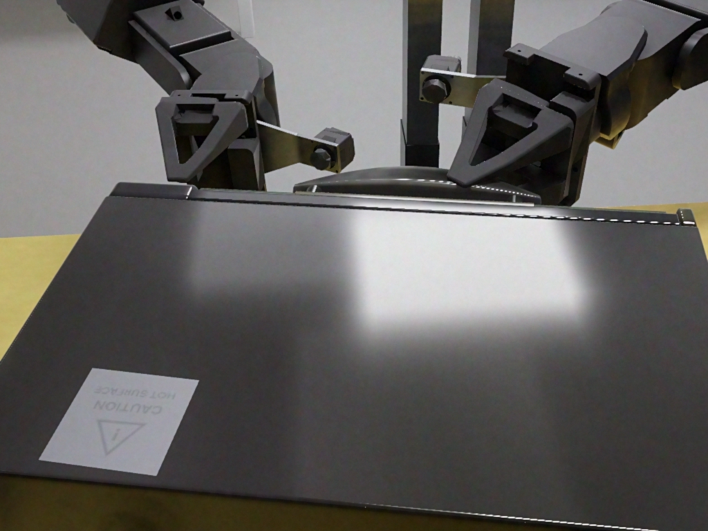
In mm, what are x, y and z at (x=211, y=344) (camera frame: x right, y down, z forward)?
(-69, 38, 429)

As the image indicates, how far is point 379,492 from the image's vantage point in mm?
357

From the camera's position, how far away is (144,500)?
0.369 metres

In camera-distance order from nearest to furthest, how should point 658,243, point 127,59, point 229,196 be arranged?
point 658,243 → point 229,196 → point 127,59

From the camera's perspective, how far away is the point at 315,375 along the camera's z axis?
0.411 meters

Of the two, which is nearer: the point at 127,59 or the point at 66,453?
the point at 66,453

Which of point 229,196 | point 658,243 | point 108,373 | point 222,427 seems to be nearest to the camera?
point 222,427

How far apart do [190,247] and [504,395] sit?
0.647 feet

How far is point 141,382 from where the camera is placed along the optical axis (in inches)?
16.14

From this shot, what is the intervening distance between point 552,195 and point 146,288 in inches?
10.42

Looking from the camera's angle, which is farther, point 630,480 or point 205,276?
point 205,276

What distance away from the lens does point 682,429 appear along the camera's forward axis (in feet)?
1.240

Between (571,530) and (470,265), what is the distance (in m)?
0.166

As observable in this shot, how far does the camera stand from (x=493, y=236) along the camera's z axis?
1.613ft

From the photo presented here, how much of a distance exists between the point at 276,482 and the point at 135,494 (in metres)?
0.059

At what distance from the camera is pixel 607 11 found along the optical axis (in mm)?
646

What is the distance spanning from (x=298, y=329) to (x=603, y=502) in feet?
0.541

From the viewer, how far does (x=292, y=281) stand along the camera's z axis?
466mm

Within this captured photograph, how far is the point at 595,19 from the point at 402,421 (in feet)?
1.254

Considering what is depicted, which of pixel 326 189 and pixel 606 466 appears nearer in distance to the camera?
pixel 606 466

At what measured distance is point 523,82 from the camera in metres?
0.580

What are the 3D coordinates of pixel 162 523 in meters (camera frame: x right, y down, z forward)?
(-0.082, 0.110, 0.378)

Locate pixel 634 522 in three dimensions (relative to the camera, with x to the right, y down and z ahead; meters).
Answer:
(0.108, 0.099, 0.342)
